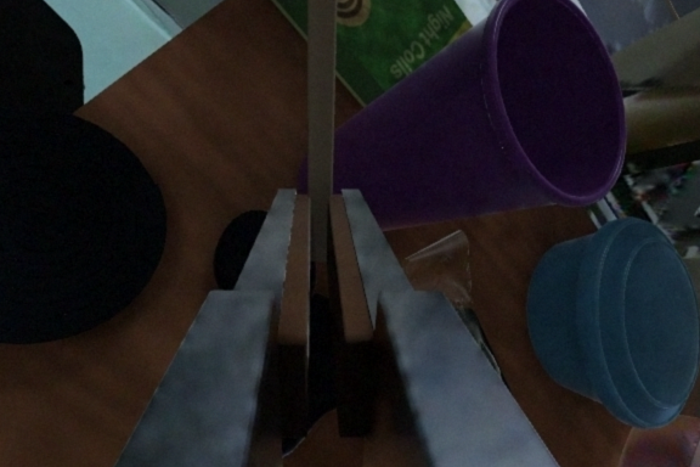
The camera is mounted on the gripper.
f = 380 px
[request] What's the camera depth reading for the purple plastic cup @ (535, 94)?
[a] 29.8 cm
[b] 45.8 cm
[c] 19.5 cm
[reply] [c]
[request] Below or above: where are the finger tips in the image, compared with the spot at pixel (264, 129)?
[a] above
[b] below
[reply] [b]
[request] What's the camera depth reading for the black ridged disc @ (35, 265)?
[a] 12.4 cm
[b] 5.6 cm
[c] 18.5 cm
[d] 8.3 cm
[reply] [c]
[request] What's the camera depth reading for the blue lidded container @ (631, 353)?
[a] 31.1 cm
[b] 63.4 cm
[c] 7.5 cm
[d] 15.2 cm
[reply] [a]
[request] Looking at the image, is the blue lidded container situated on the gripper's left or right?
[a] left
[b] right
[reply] [b]
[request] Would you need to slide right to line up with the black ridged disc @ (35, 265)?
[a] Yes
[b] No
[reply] [b]
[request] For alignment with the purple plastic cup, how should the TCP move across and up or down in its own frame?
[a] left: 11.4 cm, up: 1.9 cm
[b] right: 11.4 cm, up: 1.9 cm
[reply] [b]
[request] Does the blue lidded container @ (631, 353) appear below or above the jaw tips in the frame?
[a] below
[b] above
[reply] [a]
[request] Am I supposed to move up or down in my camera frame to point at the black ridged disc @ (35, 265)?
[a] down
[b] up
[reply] [a]
